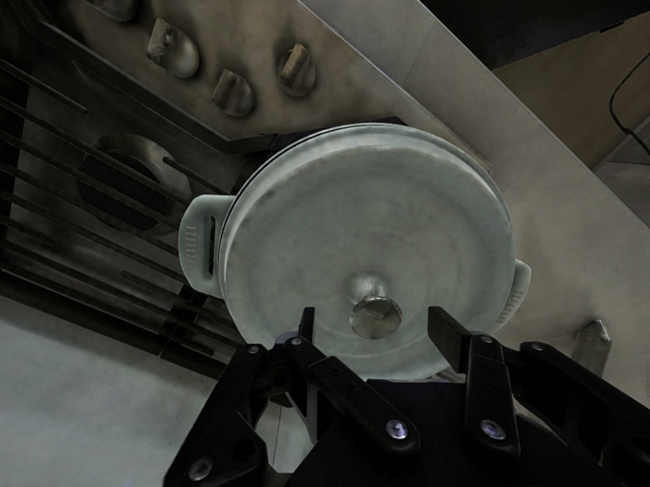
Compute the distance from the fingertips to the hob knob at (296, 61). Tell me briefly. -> Around 9 inches to the hob knob at (296, 61).
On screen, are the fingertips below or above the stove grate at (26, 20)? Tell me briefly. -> The fingertips appear below the stove grate at (26, 20) in the 2D image.
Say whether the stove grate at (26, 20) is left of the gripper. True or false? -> true
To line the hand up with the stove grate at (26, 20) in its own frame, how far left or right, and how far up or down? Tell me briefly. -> Move the gripper 12 inches left and 9 inches up.
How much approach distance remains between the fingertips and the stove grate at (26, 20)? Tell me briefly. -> It's 4 inches.
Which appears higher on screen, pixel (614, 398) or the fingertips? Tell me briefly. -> In the photo, the fingertips appear higher than pixel (614, 398).
